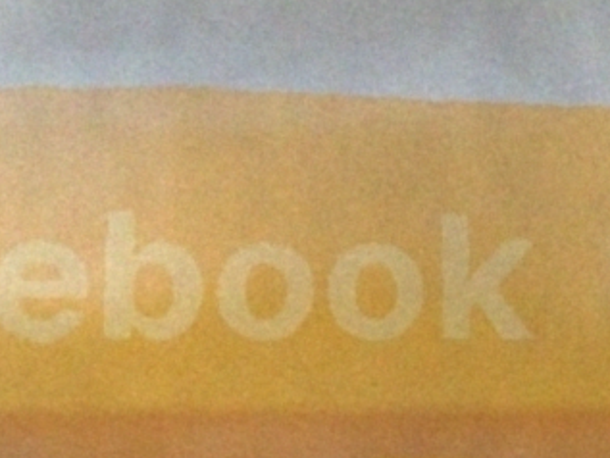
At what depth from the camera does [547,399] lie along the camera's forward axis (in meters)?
0.125

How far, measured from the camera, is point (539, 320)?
0.126m

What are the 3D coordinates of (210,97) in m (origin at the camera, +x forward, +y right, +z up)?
(0.128, -0.013, 0.018)

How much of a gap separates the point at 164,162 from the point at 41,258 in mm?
21

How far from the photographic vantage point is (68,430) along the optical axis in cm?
12.3

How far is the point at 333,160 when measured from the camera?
128mm

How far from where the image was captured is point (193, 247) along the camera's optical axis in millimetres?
126

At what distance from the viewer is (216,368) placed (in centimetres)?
12.4

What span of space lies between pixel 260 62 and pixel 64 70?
0.089 ft

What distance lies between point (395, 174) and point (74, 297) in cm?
4.6

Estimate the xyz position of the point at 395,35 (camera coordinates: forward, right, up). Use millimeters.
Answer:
(130, 13, 27)

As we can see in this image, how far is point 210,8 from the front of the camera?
0.426ft

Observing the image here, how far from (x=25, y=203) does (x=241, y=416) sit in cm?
4.1

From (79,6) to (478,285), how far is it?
0.221 feet

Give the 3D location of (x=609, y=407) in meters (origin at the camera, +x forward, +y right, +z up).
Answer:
(0.125, 0.040, -0.023)

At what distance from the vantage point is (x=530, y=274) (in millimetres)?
126

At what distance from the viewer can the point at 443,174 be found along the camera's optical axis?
12.8 cm
